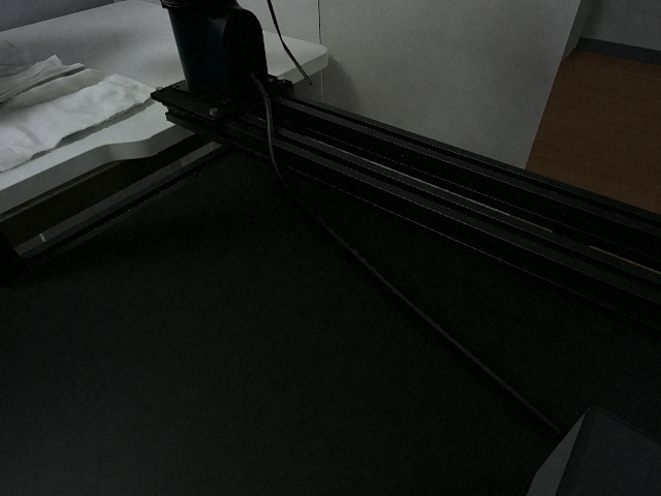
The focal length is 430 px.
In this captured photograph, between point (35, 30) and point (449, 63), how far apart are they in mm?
802

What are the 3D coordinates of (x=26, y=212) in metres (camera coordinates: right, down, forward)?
(-0.334, -0.039, 0.477)

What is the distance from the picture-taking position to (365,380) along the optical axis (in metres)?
0.27

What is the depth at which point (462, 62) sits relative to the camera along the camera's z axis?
0.71m

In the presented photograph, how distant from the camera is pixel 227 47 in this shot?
438 mm

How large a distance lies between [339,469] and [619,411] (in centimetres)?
16.3

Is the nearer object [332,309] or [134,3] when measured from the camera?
[332,309]

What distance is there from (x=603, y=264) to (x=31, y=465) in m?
0.37

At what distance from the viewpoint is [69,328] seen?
0.976 feet

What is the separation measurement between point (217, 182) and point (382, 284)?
204 mm

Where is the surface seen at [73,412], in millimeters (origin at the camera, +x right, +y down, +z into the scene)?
(-149, 96, 253)

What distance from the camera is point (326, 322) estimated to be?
0.976ft

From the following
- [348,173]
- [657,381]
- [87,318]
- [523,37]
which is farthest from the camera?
[523,37]

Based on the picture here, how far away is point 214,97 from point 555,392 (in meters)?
0.42

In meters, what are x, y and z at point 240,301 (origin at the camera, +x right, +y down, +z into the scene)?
(-0.065, 0.038, 0.313)

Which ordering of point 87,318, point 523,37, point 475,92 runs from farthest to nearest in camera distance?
1. point 475,92
2. point 523,37
3. point 87,318

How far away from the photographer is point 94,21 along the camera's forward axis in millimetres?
898

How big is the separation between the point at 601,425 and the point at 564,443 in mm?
22

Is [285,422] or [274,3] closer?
[285,422]

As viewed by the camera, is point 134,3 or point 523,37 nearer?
point 523,37

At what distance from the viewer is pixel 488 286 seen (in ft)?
1.05

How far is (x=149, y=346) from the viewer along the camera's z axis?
0.937ft

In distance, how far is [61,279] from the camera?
1.086ft
